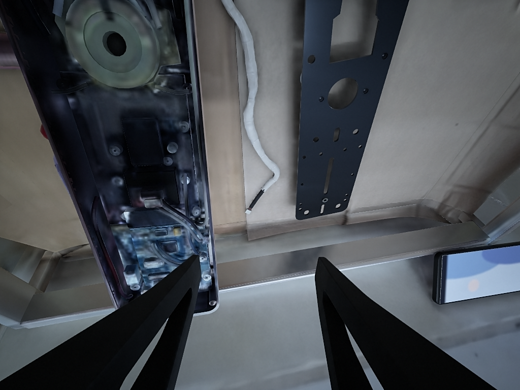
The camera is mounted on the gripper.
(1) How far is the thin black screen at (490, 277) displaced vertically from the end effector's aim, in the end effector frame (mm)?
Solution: down by 179 millimeters
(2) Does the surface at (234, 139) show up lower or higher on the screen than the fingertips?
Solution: higher
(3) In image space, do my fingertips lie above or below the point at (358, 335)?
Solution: above
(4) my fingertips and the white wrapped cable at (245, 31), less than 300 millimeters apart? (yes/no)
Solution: yes
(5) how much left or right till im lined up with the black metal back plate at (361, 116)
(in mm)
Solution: right by 92 millimeters
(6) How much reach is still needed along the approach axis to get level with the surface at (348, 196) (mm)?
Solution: ~181 millimeters
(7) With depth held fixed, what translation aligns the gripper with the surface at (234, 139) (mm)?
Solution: left by 30 millimeters; up by 19 millimeters
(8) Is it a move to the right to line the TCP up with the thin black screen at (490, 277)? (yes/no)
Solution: yes
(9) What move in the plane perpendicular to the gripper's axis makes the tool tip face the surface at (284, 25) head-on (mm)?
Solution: right by 16 millimeters; up by 114 millimeters
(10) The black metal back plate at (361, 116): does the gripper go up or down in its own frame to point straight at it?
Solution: up
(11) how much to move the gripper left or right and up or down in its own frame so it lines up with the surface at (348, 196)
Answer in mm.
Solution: right by 110 millimeters; down by 60 millimeters
